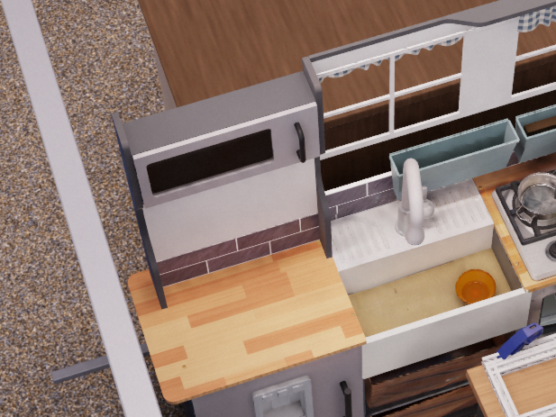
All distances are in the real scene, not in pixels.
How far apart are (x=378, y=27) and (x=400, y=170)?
0.328m

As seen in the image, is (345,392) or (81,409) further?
(81,409)

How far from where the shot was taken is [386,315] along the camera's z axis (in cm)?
308.3

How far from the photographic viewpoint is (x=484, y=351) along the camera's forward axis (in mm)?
3190

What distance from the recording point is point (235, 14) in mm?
3207

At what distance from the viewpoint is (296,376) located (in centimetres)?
298.3

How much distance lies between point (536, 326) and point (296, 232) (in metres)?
0.493

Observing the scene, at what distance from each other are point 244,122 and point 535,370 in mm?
740

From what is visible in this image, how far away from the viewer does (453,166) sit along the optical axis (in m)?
2.990

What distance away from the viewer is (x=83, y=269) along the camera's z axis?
2.113 metres

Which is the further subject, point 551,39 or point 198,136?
point 551,39

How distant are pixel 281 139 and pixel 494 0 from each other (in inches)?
28.73

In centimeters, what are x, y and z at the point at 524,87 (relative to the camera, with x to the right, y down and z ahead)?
(50.2, -24.6, 319.6)

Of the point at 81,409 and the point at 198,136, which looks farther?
the point at 81,409

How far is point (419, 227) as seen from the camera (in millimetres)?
2855

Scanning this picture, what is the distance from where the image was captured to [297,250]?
3.063 meters

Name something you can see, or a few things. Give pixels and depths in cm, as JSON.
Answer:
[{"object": "microwave door", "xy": [198, 154], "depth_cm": 265.2}, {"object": "tap spout", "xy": [415, 235], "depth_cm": 287.1}, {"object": "orange round container", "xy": [476, 282], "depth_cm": 310.5}, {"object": "silver metal pot", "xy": [535, 196], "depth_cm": 306.3}]

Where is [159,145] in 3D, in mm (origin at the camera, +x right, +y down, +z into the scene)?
(-198, -105, 2613)
